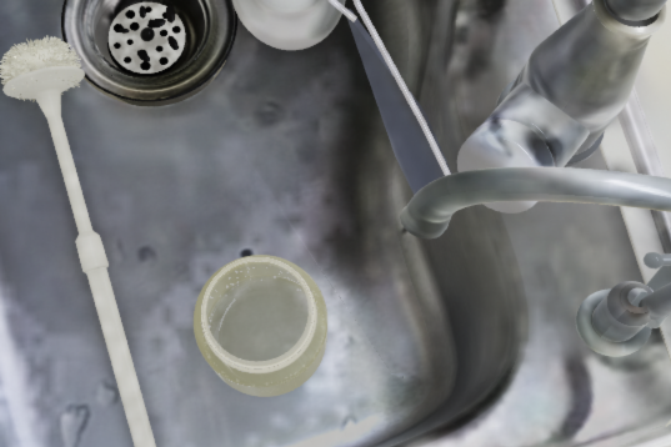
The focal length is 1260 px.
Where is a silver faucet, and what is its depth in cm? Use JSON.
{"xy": [559, 90], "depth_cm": 52.9}
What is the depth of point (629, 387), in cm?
59.4
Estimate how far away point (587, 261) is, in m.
0.602
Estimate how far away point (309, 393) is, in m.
0.779
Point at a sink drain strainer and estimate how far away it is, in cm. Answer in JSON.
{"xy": [201, 19], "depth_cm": 83.2}
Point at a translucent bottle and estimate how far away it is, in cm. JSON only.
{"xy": [270, 319], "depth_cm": 78.4}
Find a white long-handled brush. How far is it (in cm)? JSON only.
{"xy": [41, 84], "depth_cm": 76.3}
